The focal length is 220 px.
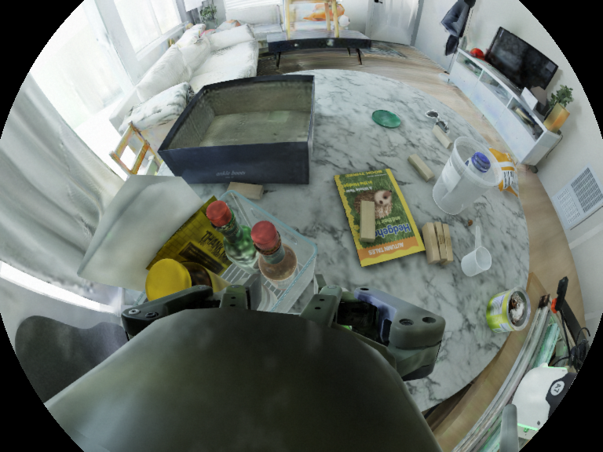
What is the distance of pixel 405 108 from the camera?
56.0 centimetres

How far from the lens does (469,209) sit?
39.5 centimetres

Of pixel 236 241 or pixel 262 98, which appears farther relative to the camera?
pixel 262 98

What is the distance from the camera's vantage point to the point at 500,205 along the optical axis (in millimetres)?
396

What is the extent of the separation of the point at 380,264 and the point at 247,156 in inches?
11.85

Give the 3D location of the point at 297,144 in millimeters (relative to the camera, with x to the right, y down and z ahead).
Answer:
(-7, -132, 334)

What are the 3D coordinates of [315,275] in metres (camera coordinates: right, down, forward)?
(0.010, 0.037, 0.155)

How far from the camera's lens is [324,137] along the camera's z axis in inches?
19.56

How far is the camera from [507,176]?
357 mm

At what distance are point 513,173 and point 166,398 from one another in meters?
0.663

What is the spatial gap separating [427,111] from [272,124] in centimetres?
49.5

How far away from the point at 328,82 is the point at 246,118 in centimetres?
33.2

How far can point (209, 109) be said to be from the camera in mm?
525

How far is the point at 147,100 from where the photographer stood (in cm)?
95.2

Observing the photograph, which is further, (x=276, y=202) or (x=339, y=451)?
(x=276, y=202)

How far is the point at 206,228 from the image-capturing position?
0.259 m

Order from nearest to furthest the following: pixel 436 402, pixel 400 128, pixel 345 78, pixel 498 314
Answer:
pixel 436 402 < pixel 498 314 < pixel 400 128 < pixel 345 78
